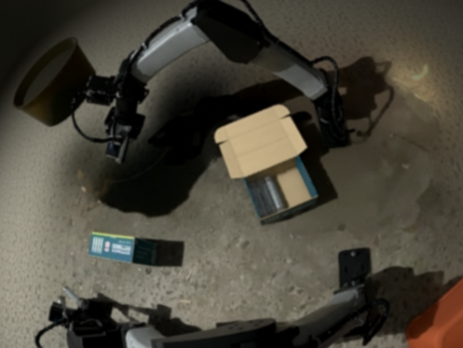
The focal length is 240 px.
**Question:** Exceeds 40 cm in width: the open blue box at (268, 154)?
**Answer:** no

**Question:** distance between the dark brown round container at (48, 77) and the open blue box at (268, 154)? Tell me briefly.
**Answer:** Around 110.8 cm, point to point.

